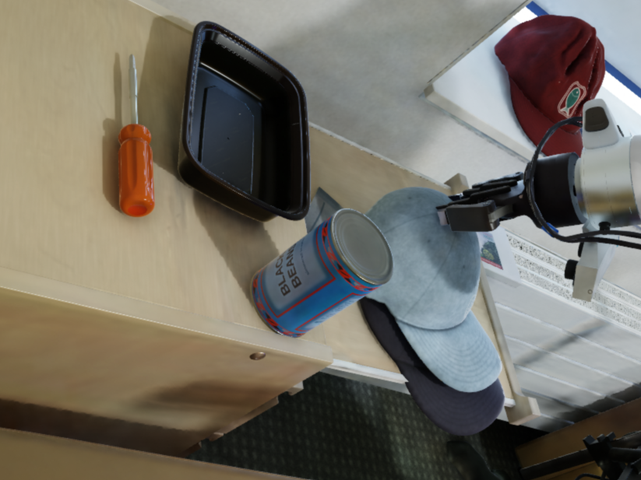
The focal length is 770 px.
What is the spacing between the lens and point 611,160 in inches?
29.53

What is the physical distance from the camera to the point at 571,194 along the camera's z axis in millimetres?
777

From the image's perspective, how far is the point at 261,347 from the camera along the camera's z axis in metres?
0.685

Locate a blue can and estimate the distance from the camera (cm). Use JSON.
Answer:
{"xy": [343, 252], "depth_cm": 64.6}

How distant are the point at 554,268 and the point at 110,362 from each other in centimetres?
106.0

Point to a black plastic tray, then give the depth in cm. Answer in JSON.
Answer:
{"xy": [262, 149], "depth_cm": 84.0}

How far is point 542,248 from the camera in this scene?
1.531 metres

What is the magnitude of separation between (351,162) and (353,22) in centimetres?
18.0

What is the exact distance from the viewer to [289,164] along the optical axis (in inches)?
31.88

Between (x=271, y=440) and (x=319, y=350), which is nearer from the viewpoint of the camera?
(x=319, y=350)

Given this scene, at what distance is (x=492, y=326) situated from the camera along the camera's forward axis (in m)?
1.054

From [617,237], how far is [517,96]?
0.480m

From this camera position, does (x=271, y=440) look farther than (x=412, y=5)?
Yes

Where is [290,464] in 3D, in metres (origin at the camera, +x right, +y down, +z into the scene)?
(-0.064, 0.477, 1.627)

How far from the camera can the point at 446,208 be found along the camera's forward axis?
2.729 feet

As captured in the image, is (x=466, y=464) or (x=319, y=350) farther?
(x=466, y=464)

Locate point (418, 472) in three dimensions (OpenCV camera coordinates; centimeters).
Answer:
(24.0, 57.1, 189.4)

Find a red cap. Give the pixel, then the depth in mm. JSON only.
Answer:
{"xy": [544, 44], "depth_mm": 1283}

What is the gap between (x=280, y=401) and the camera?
5.587ft

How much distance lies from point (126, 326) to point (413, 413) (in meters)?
1.488
